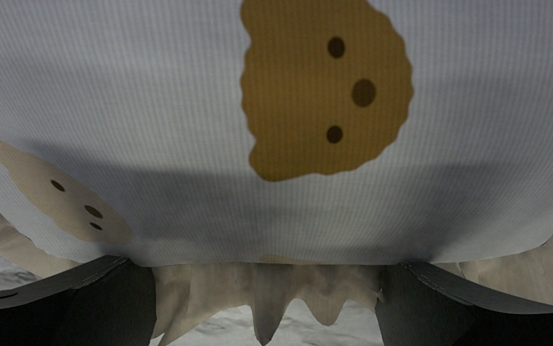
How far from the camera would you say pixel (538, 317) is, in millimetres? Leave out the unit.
51

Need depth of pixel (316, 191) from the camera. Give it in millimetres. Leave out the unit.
68

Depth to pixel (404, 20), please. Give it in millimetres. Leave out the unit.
54

